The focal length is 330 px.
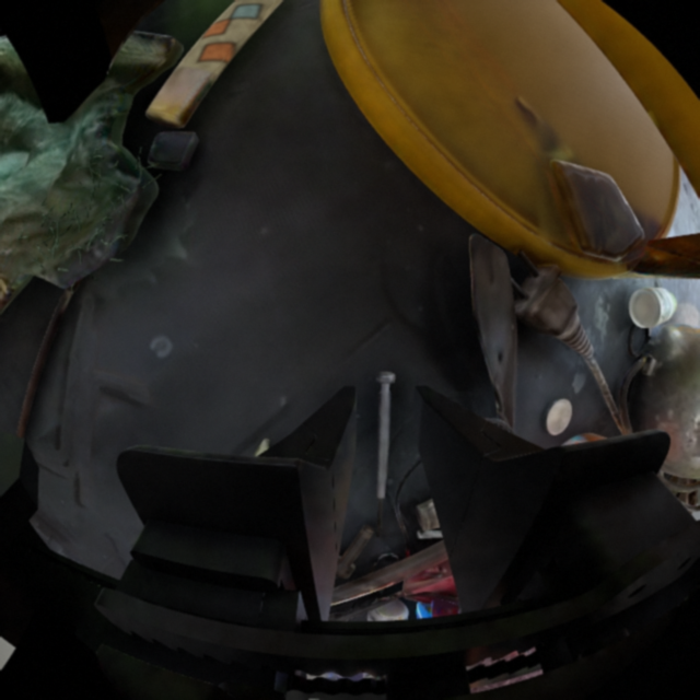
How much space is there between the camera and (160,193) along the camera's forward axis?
95 mm

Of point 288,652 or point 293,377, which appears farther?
point 293,377

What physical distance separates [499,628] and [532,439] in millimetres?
137

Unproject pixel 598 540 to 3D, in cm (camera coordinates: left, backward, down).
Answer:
(-3.3, -3.0, 2.5)

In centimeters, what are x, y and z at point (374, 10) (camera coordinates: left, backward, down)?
(-1.0, -8.3, -13.7)

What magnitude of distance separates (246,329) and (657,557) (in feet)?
0.389

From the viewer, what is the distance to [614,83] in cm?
10.1

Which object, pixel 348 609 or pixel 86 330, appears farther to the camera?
pixel 348 609

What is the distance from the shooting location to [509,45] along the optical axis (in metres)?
0.092

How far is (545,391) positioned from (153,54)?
0.679 ft

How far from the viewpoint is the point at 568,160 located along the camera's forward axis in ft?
0.354

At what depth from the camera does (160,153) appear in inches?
3.35

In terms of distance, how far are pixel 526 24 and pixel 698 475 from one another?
0.262m

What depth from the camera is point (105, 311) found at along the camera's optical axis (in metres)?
0.098

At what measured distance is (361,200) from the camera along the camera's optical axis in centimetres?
10.9

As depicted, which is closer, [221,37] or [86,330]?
[221,37]

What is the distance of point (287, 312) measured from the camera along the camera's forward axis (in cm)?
11.1
